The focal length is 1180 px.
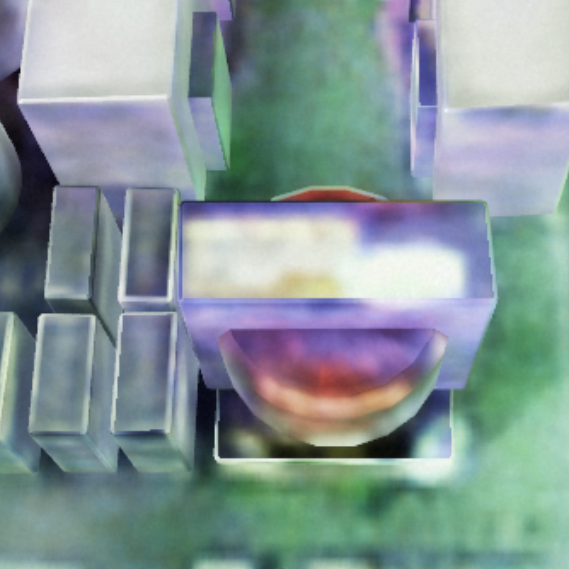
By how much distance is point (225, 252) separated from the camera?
0.470ft

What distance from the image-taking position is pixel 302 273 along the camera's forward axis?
141 millimetres

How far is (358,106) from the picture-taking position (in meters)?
0.19

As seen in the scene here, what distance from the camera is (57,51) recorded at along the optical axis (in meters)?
0.16

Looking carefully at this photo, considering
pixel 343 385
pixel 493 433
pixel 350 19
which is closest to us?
pixel 343 385

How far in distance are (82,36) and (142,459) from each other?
5.7cm

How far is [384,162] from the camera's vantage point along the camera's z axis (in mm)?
186

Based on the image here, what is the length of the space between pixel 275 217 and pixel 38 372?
38 millimetres

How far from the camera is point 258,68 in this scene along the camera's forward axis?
19.4cm

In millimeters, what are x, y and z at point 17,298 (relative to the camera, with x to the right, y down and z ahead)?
(-40, 2, 181)

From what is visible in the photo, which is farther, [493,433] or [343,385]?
[493,433]

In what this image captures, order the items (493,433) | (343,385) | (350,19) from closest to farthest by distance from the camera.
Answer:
(343,385) < (493,433) < (350,19)

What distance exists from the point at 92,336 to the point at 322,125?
2.18 inches

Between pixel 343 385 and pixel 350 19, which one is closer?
pixel 343 385

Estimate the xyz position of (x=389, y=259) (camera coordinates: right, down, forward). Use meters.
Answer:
(0.013, -0.003, 0.141)

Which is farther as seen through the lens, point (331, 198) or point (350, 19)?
point (350, 19)

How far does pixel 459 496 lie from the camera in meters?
0.16

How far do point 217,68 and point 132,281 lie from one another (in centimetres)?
3.6

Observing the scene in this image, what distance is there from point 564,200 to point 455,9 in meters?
0.04

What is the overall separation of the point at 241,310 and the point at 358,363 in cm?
1.6

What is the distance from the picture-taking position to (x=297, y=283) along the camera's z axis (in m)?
0.14

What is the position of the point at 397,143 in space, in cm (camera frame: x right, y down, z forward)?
(1.8, -2.2, 18.7)

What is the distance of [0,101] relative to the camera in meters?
0.20
